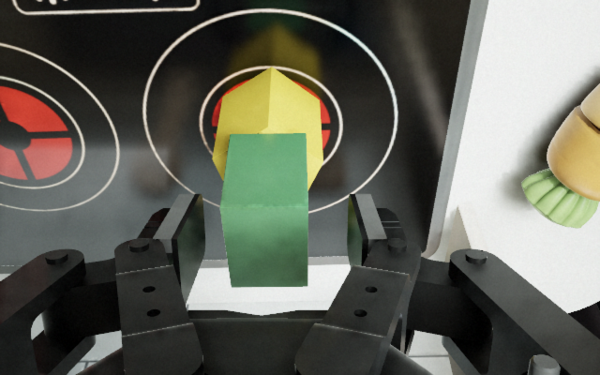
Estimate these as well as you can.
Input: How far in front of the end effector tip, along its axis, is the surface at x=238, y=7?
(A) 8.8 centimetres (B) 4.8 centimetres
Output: B
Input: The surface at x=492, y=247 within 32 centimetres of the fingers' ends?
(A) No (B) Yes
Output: B
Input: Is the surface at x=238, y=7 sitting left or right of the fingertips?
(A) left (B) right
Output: A
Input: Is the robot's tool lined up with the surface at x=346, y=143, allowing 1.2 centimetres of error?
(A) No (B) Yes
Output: A
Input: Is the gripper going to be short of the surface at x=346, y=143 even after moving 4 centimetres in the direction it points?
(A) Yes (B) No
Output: A
